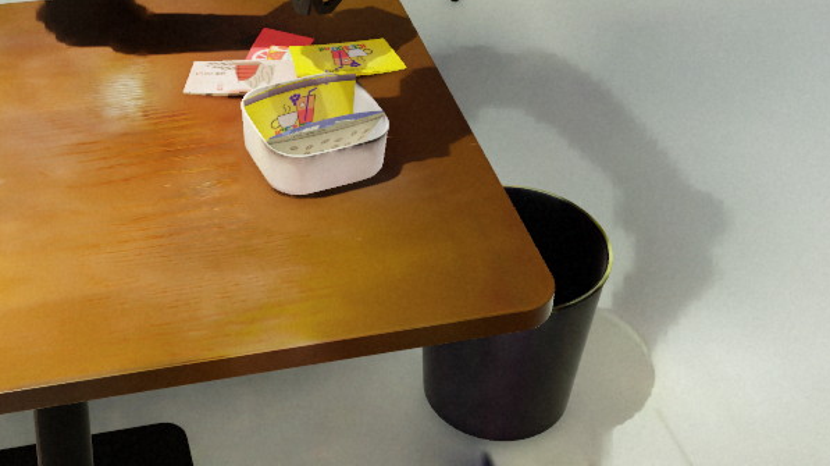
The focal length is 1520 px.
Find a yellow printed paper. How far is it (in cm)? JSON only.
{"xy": [376, 52], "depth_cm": 164.9}
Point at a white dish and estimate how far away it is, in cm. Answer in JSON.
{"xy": [321, 175], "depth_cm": 143.4}
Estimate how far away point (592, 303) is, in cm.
189.5
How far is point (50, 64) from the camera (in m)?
1.605
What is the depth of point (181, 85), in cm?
158.6
